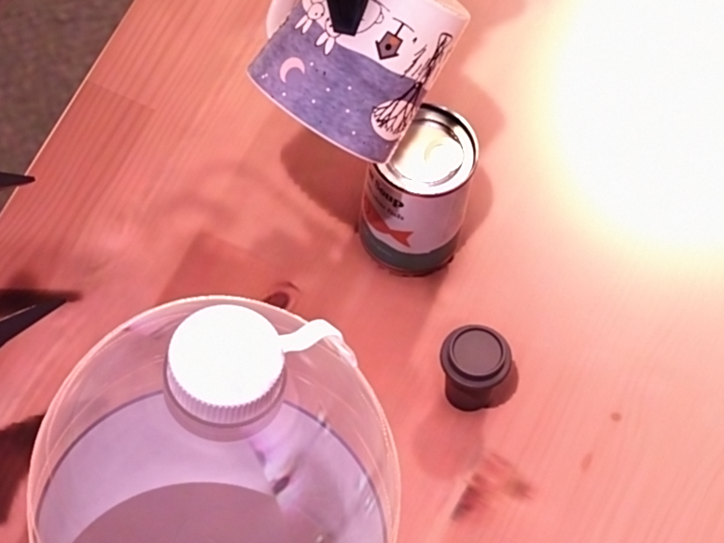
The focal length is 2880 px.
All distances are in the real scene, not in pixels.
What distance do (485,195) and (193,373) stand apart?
506 millimetres

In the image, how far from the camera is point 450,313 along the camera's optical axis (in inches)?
59.11

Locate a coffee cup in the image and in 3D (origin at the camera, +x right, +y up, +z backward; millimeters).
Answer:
[327, 76], at (-16, 90, -1336)

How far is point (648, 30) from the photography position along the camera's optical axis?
1601 millimetres

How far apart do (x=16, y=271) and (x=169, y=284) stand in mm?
79

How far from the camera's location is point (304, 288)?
59.12 inches

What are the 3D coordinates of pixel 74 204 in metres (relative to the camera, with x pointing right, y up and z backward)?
(-0.151, 0.035, -1.516)

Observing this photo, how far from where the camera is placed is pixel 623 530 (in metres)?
1.447

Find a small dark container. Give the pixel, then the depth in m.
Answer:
[490,355], 1.441 m

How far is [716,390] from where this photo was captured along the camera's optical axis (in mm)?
1491

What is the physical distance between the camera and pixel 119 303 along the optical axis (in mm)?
1489

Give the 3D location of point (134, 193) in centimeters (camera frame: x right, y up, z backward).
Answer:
(-12.0, 4.1, -152.2)

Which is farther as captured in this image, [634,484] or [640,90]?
[640,90]

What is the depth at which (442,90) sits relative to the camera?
5.151ft

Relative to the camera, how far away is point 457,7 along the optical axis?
1365mm

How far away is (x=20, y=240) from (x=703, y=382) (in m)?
0.362

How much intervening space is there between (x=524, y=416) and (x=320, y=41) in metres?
0.249

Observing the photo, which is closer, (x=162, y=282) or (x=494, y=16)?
(x=162, y=282)

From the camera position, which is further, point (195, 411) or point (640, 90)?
point (640, 90)
